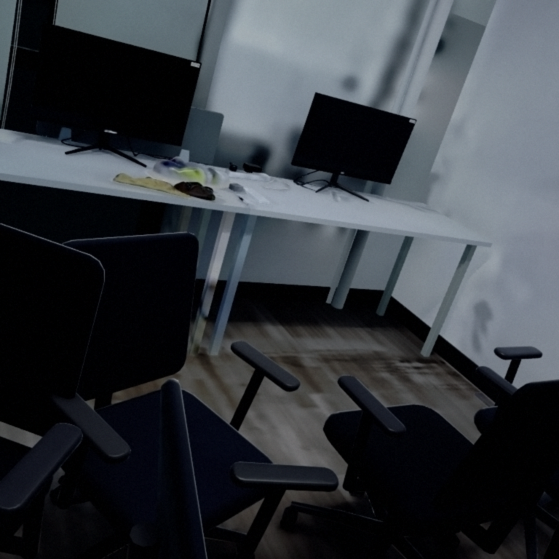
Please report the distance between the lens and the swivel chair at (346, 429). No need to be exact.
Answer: 179 centimetres.
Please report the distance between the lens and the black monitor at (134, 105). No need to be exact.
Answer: 252 centimetres.
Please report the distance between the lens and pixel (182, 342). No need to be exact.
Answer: 180 centimetres.
